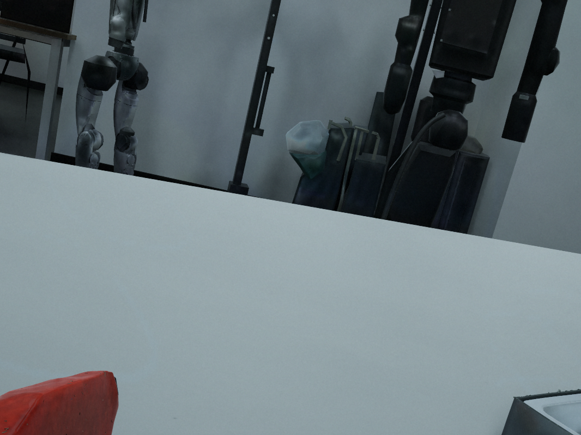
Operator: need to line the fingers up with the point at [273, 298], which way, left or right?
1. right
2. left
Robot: 2. left
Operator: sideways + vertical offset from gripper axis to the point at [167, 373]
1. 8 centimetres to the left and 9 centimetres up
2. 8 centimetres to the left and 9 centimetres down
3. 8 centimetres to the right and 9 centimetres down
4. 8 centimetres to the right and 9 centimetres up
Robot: 2. 8 centimetres to the left and 9 centimetres down
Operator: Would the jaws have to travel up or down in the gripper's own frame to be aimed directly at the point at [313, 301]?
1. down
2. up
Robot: 1. down
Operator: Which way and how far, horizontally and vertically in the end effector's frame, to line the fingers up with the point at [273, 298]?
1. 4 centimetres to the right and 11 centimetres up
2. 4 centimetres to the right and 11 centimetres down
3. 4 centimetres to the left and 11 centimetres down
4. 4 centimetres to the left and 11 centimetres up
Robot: 3. 4 centimetres to the left and 11 centimetres down
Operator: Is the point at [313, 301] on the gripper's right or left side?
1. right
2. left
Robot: 2. left
